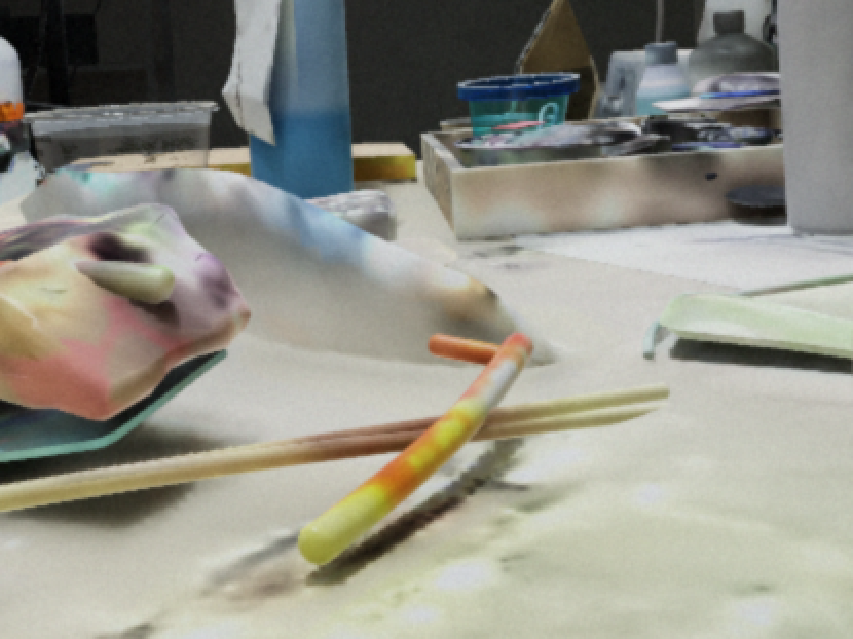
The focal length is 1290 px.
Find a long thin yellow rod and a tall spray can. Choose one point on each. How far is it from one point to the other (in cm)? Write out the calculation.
Long thin yellow rod: pixel (7, 498), depth: about 22.2 cm
Tall spray can: pixel (268, 95), depth: about 77.1 cm
Offset in the image plane: about 12.6 cm
Depth offset = 77.1 - 22.2 = 54.9 cm
Distance = sqrt(offset in the image plane^2 + depth offset^2) = sqrt(12.6^2 + 54.9^2) = 56.3 cm
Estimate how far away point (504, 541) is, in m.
0.253
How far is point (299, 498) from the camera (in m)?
0.285
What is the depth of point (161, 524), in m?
0.273
